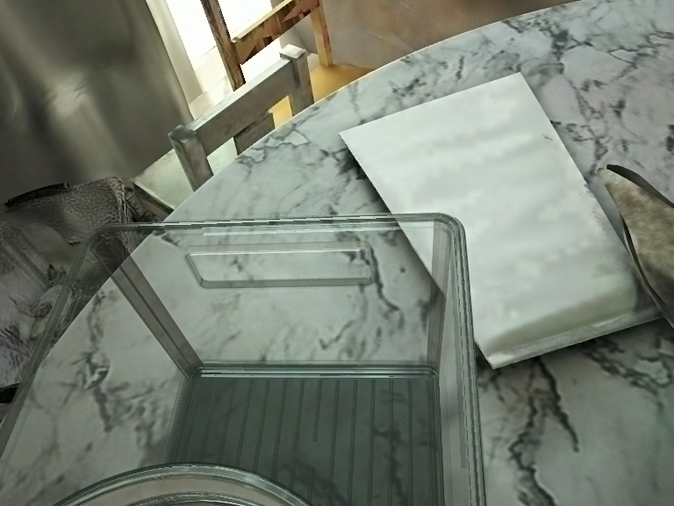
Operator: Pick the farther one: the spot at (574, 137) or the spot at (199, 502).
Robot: The spot at (574, 137)
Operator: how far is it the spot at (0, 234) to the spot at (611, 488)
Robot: Around 1.214 m
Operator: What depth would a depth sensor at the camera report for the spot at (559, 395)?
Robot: Around 0.295 m
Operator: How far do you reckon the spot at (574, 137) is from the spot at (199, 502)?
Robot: Around 0.361 m
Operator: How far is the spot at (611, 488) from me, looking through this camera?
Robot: Around 0.265 m
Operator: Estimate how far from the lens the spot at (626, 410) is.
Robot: Around 0.286 m
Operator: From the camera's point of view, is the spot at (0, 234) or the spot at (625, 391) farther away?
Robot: The spot at (0, 234)
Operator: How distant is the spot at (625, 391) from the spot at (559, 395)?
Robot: Around 0.033 m
